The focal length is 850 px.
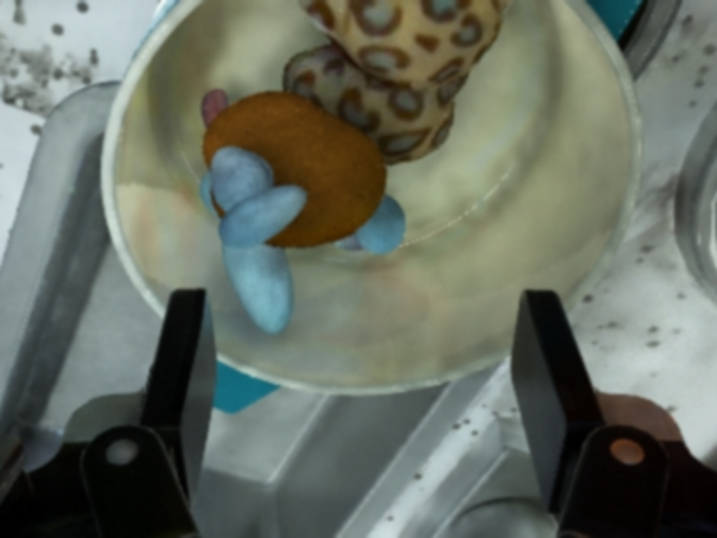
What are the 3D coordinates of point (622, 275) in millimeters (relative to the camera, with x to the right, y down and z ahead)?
(97, 2, 317)

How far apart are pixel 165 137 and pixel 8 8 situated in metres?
0.058

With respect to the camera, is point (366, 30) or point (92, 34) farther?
point (92, 34)

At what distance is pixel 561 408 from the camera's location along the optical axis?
0.442ft

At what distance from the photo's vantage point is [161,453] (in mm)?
122

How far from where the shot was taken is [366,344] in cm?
24.6

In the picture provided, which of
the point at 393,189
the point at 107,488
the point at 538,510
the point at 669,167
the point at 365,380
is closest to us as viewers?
the point at 107,488

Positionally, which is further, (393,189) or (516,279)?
(393,189)

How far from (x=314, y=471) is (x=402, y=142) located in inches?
10.15

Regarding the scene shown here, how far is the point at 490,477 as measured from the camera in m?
0.353

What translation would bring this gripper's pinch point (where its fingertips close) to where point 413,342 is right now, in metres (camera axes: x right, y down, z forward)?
(0.015, 0.013, 0.075)

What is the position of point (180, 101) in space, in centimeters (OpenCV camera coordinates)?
(-5.0, -4.7, 23.9)

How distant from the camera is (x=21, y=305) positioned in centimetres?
30.0

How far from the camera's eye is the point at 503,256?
250 millimetres

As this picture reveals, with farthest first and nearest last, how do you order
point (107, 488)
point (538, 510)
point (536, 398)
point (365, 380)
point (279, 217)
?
point (538, 510) > point (365, 380) > point (279, 217) > point (536, 398) > point (107, 488)

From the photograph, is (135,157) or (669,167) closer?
(135,157)

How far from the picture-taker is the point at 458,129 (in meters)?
0.251

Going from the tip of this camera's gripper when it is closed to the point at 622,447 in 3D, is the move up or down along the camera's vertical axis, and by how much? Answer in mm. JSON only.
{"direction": "down", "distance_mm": 18}

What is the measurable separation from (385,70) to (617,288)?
0.539 feet

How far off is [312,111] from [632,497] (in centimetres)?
11.3

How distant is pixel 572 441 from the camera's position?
0.437 ft

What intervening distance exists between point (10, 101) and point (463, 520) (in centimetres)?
24.0

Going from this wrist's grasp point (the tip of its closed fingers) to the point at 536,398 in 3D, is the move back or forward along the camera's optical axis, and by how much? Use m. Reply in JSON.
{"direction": "back", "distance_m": 0.020}

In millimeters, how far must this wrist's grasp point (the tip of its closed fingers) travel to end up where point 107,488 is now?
68

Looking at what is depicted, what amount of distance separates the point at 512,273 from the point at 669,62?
8.7 cm

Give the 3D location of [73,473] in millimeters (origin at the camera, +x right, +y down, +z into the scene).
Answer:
(-42, 30, 125)

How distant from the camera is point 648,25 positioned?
0.811 ft
